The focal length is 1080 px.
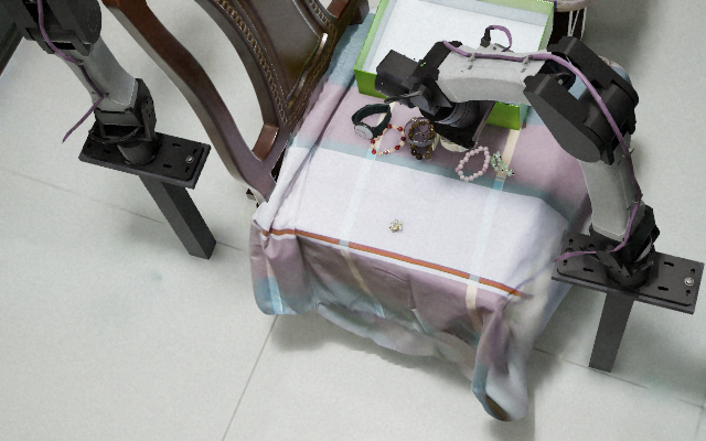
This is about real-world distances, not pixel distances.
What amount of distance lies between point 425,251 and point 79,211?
88.1 centimetres

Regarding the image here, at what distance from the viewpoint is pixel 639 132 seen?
217.9 cm

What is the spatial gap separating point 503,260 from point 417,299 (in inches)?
6.16

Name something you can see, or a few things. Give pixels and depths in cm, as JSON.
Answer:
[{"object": "black watch", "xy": [359, 126], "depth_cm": 173.0}]

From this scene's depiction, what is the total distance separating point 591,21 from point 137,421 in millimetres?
1245

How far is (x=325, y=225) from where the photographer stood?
169.4 cm

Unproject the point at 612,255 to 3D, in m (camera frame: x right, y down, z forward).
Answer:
(0.356, 0.048, 1.477)

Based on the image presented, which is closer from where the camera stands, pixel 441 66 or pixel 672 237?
pixel 441 66

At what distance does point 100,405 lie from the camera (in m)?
2.045

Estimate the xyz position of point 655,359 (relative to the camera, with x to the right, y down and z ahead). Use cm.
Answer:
(55.8, 25.7, 198.7)

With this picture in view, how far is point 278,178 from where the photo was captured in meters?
1.709

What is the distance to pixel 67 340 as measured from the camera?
6.906ft

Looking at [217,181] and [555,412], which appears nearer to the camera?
[555,412]

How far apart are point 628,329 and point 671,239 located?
0.204m

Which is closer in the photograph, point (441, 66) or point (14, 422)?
point (441, 66)

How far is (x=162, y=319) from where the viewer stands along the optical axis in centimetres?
210.5

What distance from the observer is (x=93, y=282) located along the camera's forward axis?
84.65 inches

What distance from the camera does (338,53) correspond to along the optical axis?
1.805 meters
